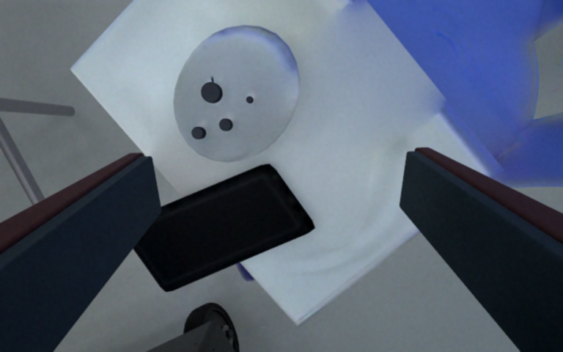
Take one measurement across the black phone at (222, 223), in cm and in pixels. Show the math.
Actual span ≈ 13.7 cm
Opposite edges: (140, 259), (293, 194)
Apparent span = √((293 − 140)² + (259 − 194)²) = 166 px
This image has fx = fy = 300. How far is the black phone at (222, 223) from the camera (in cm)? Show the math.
Depth = focal length × actual span / apparent span = 300 × 13.7 / 166 = 24.8 cm
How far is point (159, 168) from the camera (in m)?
0.243
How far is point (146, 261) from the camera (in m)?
0.245
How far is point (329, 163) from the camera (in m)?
0.233
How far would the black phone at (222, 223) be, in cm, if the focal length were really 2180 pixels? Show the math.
Depth = focal length × actual span / apparent span = 2180 × 13.7 / 166 = 179.9 cm
